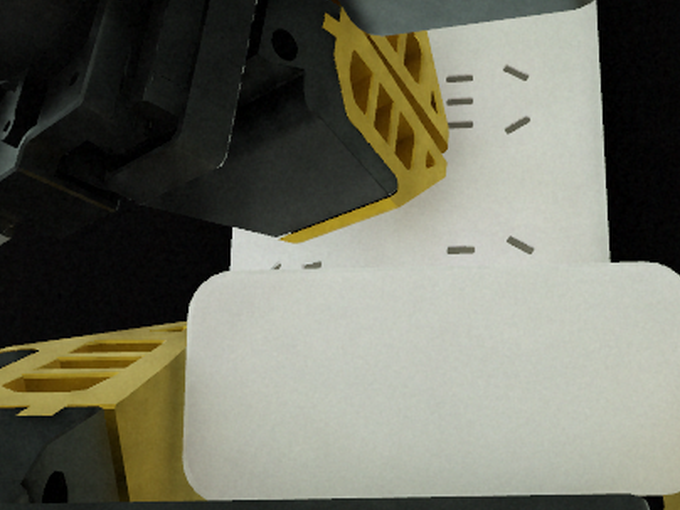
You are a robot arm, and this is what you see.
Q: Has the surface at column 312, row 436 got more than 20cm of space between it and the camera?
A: no
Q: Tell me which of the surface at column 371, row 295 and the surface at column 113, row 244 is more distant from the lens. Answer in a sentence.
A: Seen from the camera, of the surface at column 371, row 295 and the surface at column 113, row 244 the further one is the surface at column 113, row 244.
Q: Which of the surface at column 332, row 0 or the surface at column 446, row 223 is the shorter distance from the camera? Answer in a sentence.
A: Of the surface at column 332, row 0 and the surface at column 446, row 223, the shallower in depth is the surface at column 332, row 0.
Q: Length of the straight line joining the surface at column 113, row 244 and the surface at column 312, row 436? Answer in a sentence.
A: The vector from the surface at column 113, row 244 to the surface at column 312, row 436 has a length of 22.1cm.
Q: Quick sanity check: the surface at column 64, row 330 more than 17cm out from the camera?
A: yes
